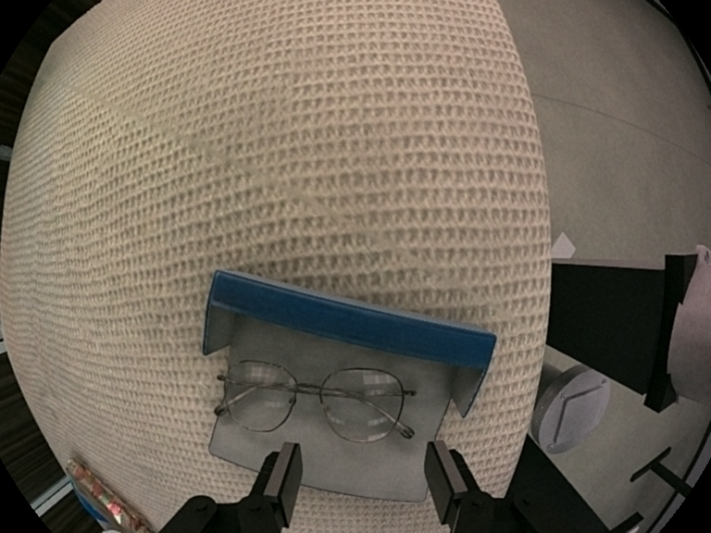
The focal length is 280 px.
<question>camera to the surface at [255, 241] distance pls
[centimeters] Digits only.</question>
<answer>17.0</answer>
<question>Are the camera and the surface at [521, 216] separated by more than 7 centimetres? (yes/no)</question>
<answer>yes</answer>
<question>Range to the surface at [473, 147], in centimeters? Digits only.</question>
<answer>16.2</answer>
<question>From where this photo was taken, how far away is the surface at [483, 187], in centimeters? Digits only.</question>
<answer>16.3</answer>
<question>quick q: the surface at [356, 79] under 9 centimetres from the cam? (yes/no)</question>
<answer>no</answer>
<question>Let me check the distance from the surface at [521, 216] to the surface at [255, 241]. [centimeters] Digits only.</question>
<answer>17.7</answer>
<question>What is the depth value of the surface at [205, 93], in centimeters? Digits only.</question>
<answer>16.7</answer>
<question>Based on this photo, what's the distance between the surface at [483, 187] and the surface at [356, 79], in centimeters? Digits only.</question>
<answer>11.4</answer>
